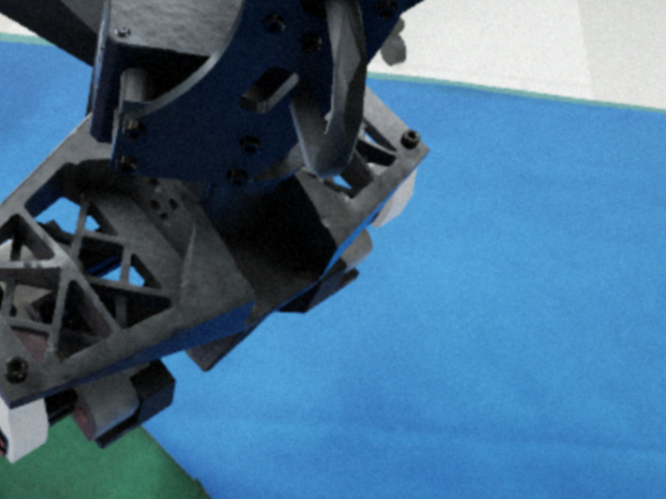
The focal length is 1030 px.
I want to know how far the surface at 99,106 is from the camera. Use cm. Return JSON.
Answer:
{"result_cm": 22.2}
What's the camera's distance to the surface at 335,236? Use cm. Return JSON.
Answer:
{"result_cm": 27.1}
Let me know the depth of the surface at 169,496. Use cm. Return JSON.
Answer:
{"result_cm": 37.5}
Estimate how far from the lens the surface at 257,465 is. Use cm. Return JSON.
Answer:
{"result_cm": 39.3}
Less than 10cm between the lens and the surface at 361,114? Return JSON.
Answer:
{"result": false}
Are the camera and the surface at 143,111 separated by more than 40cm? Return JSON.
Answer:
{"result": false}
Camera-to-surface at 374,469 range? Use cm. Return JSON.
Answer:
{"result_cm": 39.6}
